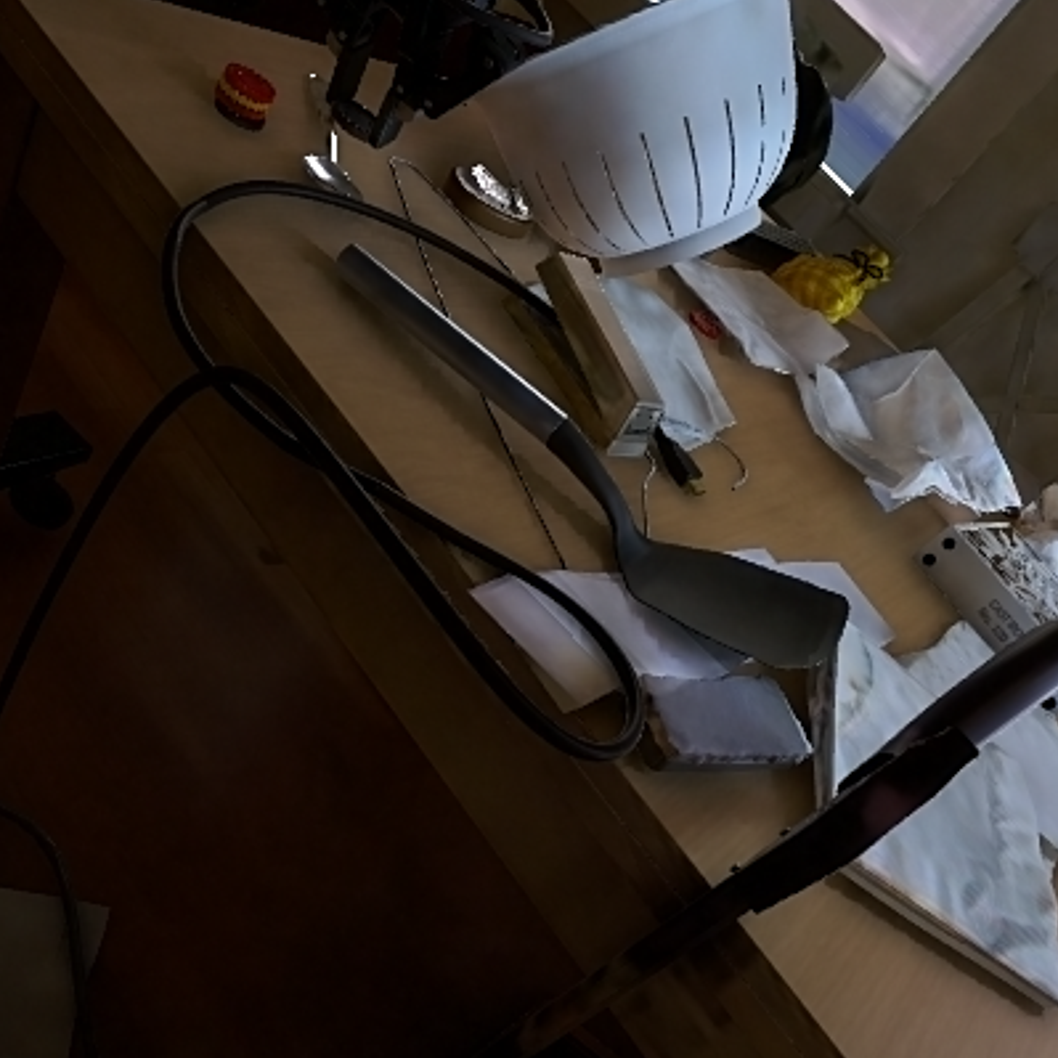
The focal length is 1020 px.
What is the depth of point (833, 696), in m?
0.536
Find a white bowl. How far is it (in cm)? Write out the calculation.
Location: (722, 59)
Edges: (618, 18), (715, 246)
Apparent size = sqrt((715 - 618)**2 + (246 - 18)**2) = 248 px
True size ~ 16.8 cm
Distance = focal length * true size / apparent size = 1020 * 16.8 / 248 = 69.1 cm
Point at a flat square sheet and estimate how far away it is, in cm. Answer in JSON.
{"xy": [6, 1006], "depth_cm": 94.7}
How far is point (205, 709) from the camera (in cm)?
127.5
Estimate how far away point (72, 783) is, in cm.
111.9
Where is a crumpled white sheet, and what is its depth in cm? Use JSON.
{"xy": [918, 420], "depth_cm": 86.5}
